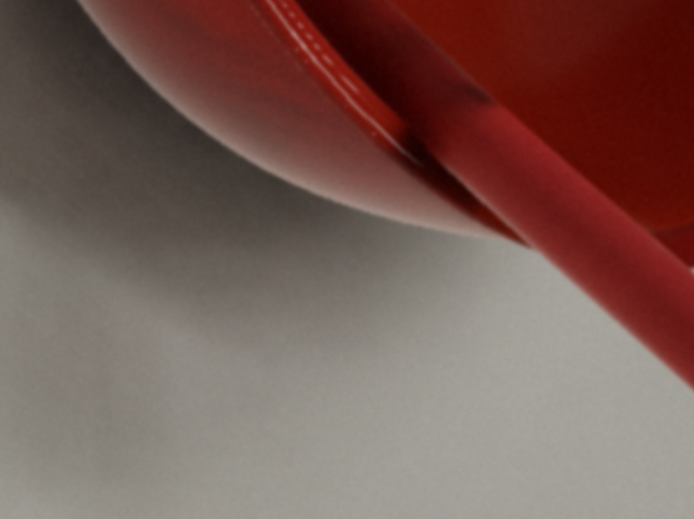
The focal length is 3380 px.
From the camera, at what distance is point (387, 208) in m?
0.422

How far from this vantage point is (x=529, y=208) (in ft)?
1.252

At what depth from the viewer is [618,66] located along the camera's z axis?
0.486 meters

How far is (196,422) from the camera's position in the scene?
0.437 metres

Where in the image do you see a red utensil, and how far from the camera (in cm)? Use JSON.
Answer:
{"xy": [562, 205], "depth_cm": 37.9}

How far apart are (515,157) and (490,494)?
0.103 meters

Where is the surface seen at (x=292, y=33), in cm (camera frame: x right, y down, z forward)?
(-0.6, -2.6, 38.3)

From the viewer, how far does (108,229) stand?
434 mm

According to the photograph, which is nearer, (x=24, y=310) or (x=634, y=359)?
(x=24, y=310)

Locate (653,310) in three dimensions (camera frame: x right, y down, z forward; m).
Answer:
(0.033, 0.006, 0.370)

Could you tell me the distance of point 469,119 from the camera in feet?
1.278

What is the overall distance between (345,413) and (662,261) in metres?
0.094

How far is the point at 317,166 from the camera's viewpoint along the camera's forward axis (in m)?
0.415

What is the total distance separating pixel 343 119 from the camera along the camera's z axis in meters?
0.396

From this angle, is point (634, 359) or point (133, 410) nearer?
point (133, 410)

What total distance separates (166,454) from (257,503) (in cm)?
1.7
